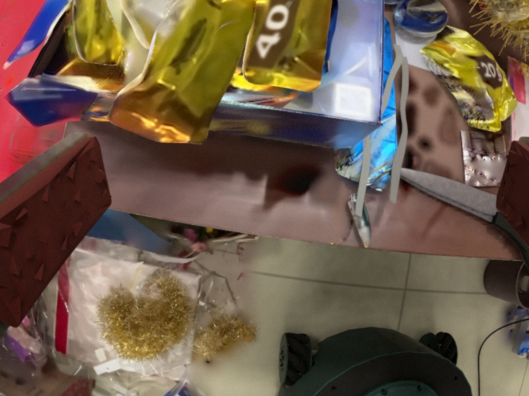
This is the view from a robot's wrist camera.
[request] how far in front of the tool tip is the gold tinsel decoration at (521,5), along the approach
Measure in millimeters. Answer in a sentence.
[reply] Ignoring sideways offset, the gold tinsel decoration at (521,5) is ahead of the fingertips along the approach axis by 164 mm.
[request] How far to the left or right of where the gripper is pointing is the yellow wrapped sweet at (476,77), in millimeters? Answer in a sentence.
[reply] The left/right gap between the gripper fingers and the yellow wrapped sweet at (476,77) measures 124 mm right.
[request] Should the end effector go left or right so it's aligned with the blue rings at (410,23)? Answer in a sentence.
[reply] To reach the blue rings at (410,23), the hand has to go right.
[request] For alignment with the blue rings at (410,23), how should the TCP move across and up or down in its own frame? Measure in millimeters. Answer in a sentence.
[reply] In the gripper's frame, pointing the fingers straight at the blue rings at (410,23) calls for a shift of 79 mm right and 25 mm up.
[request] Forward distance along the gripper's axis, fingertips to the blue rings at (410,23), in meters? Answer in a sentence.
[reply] Only counting the approach direction, the blue rings at (410,23) is forward of the fingertip plane by 0.202 m.
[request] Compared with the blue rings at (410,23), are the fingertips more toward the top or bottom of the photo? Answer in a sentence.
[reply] The fingertips are nearer the bottom of the photo than the blue rings at (410,23).
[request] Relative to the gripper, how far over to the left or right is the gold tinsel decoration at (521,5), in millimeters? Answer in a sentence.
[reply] The side-to-side move that centers the gripper on the gold tinsel decoration at (521,5) is 151 mm right.
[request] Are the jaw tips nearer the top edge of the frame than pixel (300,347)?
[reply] Yes.
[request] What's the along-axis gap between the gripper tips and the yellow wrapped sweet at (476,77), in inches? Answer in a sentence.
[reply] Measured along the approach axis, the fingertips are short of the yellow wrapped sweet at (476,77) by 6.8 in.
